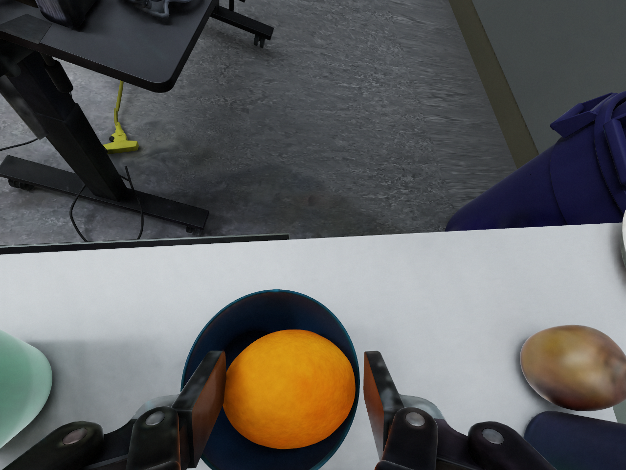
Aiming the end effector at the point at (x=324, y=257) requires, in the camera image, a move up.
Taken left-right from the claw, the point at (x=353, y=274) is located 1.6in to the right.
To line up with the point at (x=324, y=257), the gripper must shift right.
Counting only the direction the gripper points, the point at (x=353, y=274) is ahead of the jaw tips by 4.6in.
